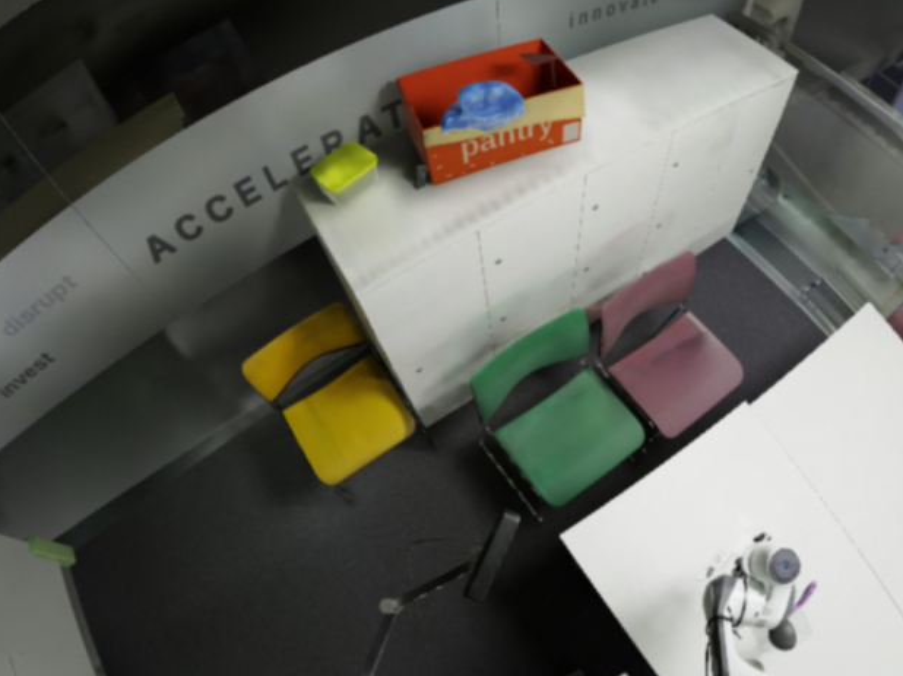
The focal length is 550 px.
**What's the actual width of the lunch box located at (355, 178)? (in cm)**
Approximately 18 cm

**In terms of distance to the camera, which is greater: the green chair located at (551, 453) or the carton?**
The green chair

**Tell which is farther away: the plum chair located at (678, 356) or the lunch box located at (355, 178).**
The plum chair

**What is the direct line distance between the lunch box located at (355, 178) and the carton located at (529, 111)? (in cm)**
Approximately 54 cm

